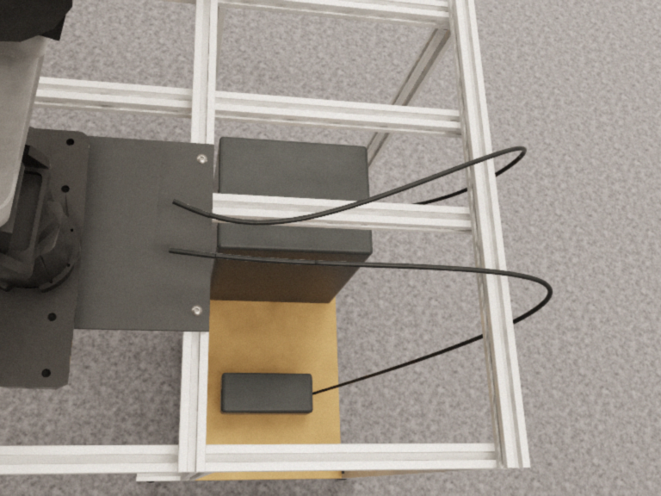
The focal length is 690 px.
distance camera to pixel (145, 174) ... 22 in.
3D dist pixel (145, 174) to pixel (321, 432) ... 25 in.
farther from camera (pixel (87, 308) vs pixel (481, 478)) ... Pixel (481, 478).
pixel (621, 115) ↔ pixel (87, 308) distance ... 53 in.
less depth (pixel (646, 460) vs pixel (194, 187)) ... Pixel (194, 187).
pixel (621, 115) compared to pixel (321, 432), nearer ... Pixel (321, 432).
